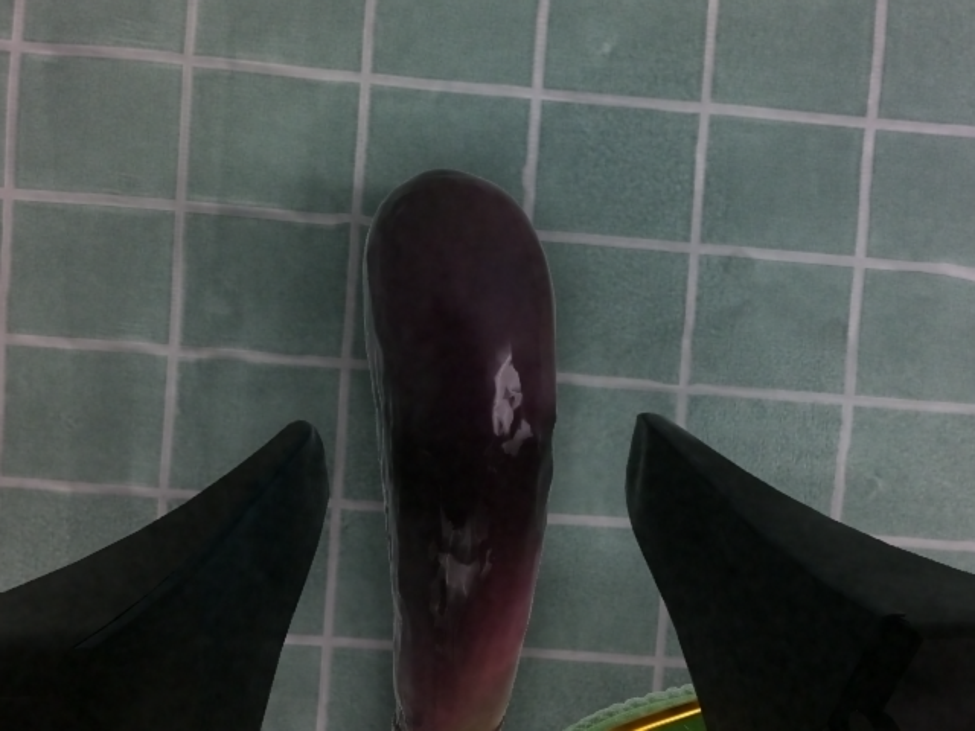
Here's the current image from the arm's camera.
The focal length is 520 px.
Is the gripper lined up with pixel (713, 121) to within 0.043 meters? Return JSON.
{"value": false}
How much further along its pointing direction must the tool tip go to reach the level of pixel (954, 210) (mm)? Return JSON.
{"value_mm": 49}
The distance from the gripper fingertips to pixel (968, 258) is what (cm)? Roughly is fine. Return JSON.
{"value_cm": 15}
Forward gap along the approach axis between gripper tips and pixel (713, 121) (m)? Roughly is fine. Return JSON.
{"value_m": 0.06}
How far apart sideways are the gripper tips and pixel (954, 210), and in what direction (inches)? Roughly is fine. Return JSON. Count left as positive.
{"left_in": -5}
